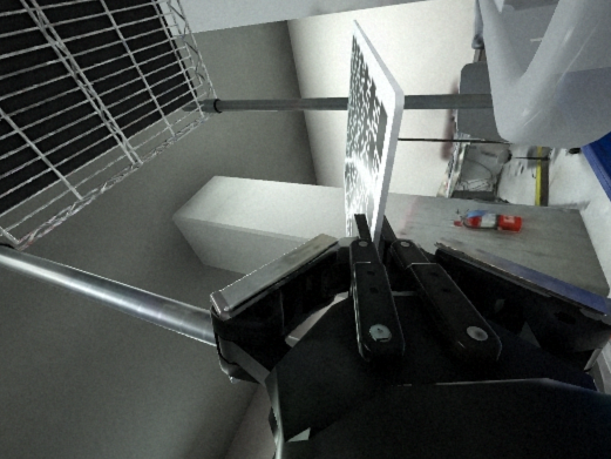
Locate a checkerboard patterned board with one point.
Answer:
[379, 159]

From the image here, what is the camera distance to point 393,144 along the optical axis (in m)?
0.100

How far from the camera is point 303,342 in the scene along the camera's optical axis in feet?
0.259

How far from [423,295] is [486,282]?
3.4cm

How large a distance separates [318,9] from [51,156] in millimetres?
1021

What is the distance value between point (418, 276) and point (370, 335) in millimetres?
34

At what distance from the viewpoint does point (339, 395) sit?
0.064 m

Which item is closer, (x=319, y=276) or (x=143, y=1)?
(x=319, y=276)

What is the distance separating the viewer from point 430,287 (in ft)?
0.291

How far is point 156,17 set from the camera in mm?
568

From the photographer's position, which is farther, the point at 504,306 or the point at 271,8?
the point at 271,8

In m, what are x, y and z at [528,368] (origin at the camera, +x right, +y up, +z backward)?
(0.058, -0.036, -0.068)

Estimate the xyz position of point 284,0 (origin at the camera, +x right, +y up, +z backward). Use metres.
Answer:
(-0.070, 0.867, -1.064)

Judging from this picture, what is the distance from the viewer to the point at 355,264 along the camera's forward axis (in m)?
0.103

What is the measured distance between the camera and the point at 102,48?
1.631 feet

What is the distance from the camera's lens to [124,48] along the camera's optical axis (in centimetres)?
52.8

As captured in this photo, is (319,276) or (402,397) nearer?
(402,397)

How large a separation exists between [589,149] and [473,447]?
33.8 centimetres
